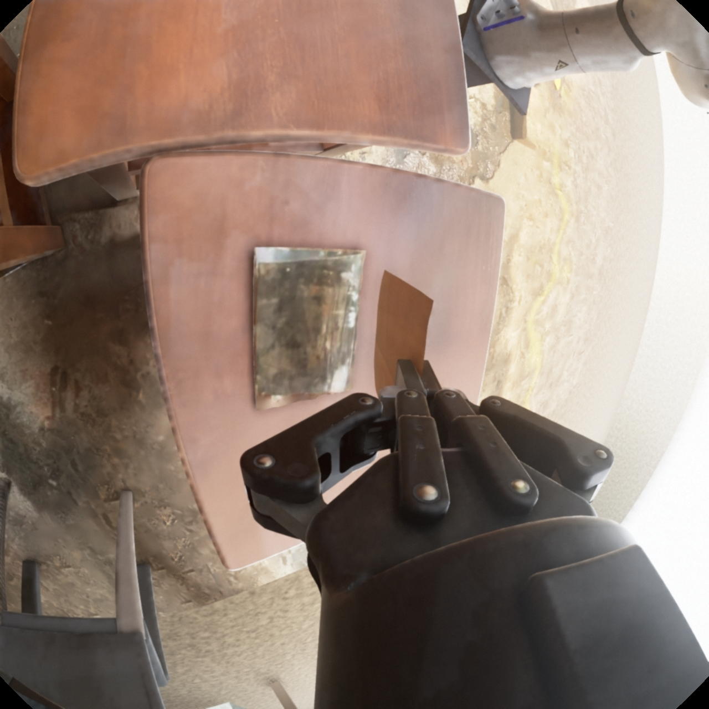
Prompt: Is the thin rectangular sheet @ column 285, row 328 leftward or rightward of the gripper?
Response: left

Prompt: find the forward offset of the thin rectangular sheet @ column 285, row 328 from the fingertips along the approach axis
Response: 8.0 cm

